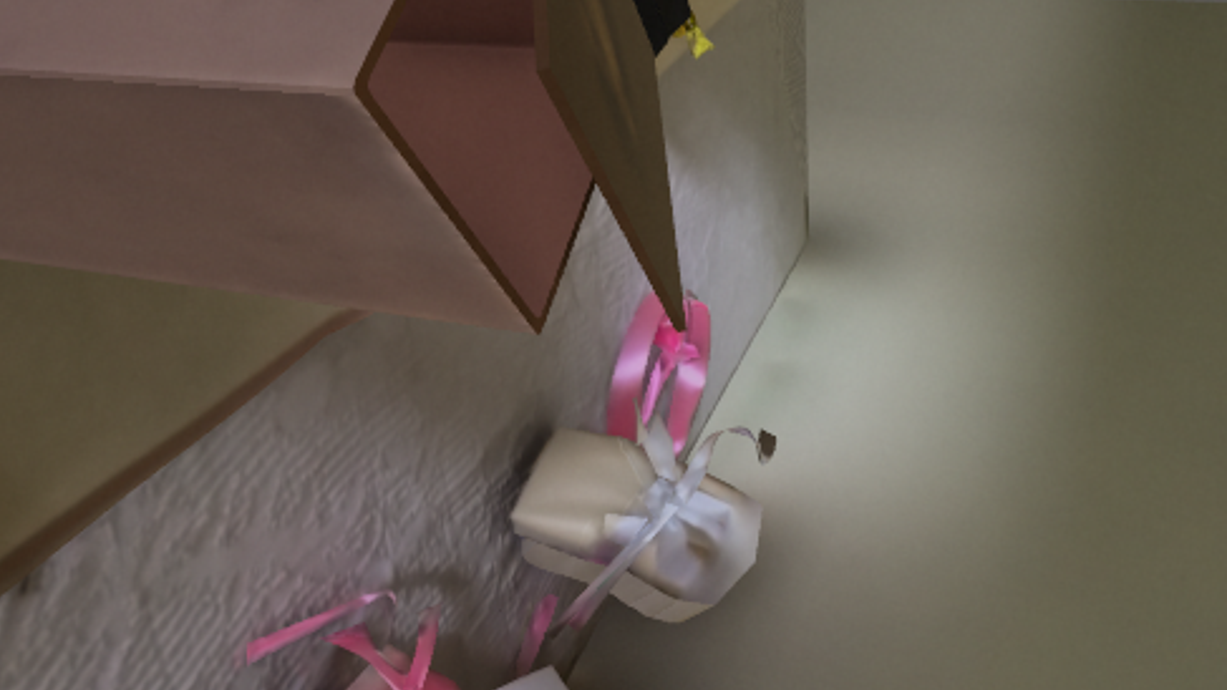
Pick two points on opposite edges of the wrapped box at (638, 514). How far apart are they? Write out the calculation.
Actual size ≈ 12.2 cm
Edge pixels: (521, 549), (735, 486)
Apparent size = √((735 − 521)² + (549 − 486)²) = 223 px
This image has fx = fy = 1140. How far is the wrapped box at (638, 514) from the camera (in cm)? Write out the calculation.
Depth = focal length × actual size / apparent size = 1140 × 12.2 / 223 = 62.4 cm
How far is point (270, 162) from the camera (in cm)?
15.8
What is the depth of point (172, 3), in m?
0.153
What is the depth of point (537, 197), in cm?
20.0
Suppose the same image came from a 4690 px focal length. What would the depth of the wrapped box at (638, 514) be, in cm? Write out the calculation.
Depth = focal length × actual size / apparent size = 4690 × 12.2 / 223 = 256.6 cm
